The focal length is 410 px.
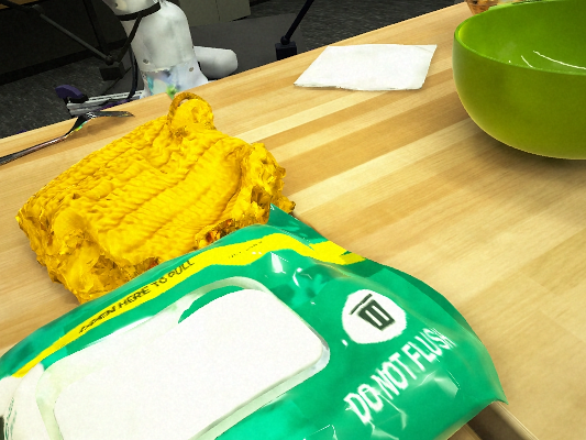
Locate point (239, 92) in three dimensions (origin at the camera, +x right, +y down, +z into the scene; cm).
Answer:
(-7.0, -16.5, 53.5)

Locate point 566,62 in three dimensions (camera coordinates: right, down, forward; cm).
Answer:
(26.1, -15.1, 40.6)

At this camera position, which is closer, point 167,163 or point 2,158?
point 167,163

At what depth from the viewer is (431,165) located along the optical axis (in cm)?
35.9

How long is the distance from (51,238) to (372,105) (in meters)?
0.344

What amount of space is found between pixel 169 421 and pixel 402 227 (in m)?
0.209

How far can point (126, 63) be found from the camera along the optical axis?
4.356ft

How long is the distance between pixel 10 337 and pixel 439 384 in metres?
0.252

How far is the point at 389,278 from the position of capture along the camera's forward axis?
8.84 inches

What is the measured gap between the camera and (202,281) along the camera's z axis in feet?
0.669

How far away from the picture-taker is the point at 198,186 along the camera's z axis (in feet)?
1.040

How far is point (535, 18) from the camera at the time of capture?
1.309 feet

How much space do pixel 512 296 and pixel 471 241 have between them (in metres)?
0.049

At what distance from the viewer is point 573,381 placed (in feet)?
0.670

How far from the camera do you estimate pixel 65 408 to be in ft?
0.481

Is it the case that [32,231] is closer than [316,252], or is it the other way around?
[316,252]

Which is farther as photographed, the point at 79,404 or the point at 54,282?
the point at 54,282
